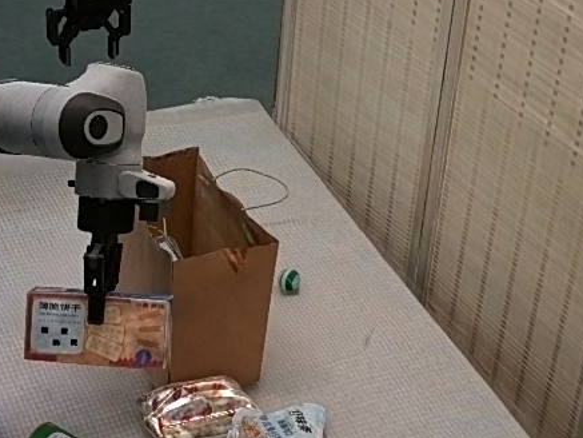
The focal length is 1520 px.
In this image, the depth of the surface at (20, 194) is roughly 2.77 metres.
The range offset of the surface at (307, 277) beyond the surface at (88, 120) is 0.62 metres.
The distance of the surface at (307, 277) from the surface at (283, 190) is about 0.26 metres.
